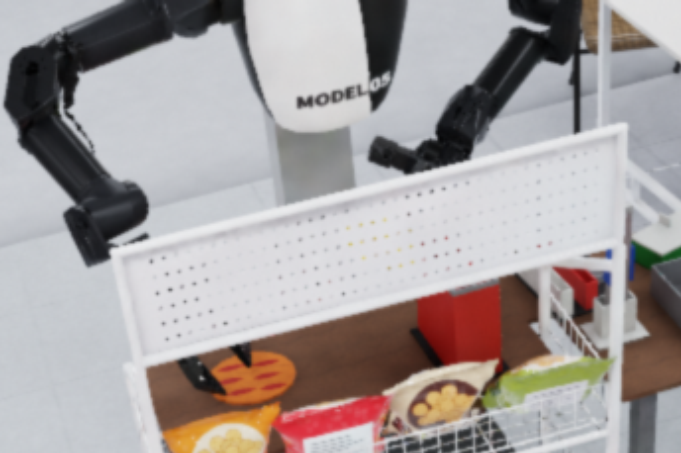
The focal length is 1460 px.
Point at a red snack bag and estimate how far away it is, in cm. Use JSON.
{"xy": [341, 416], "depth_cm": 207.7}
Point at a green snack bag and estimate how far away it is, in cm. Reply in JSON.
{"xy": [539, 368], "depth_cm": 212.3}
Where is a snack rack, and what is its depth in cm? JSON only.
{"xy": [614, 145], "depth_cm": 191.4}
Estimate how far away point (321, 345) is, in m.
2.458
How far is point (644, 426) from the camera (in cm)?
230.0
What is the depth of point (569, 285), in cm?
239.8
